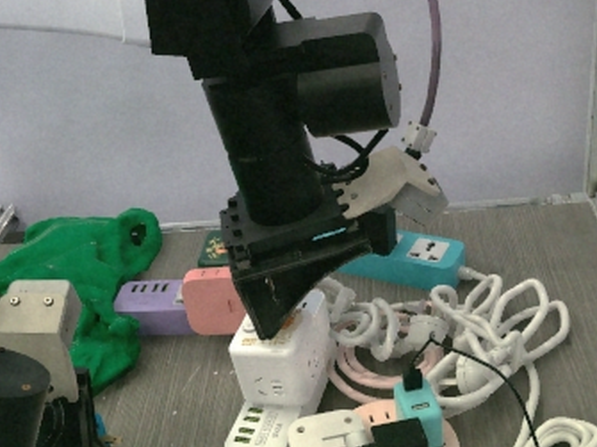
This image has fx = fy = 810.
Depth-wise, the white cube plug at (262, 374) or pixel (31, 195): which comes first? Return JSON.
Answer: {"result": "white cube plug at (262, 374)"}
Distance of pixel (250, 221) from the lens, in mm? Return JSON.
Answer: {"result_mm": 575}
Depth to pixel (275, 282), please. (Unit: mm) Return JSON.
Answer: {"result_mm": 594}
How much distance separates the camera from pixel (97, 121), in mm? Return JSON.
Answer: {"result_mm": 988}
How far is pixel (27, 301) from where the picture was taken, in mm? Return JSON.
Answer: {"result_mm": 493}
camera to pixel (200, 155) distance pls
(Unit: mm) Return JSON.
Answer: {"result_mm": 1004}
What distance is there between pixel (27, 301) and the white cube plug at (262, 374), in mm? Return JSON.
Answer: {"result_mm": 204}
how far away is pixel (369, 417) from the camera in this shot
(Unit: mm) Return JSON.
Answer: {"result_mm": 632}
